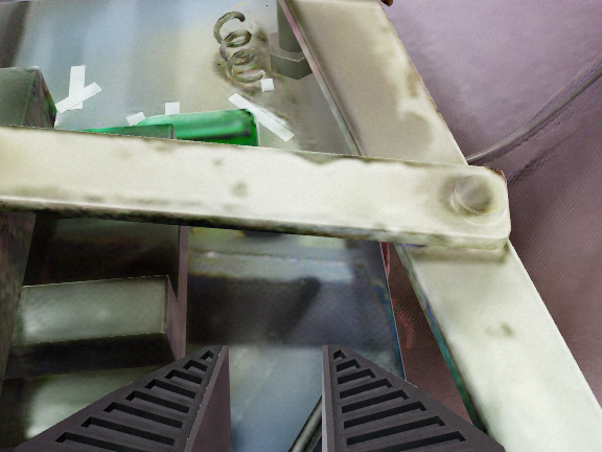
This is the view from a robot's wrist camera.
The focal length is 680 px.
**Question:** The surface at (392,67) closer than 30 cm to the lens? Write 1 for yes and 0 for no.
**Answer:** 1

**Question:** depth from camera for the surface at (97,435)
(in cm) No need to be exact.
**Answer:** 10 cm.

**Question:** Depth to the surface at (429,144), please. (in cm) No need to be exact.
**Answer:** 15 cm.

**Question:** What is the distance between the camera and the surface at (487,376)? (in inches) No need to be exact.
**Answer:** 5 in.

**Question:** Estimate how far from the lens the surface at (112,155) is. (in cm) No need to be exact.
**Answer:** 14 cm.

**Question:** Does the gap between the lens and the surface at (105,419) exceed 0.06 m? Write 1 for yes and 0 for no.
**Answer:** 1

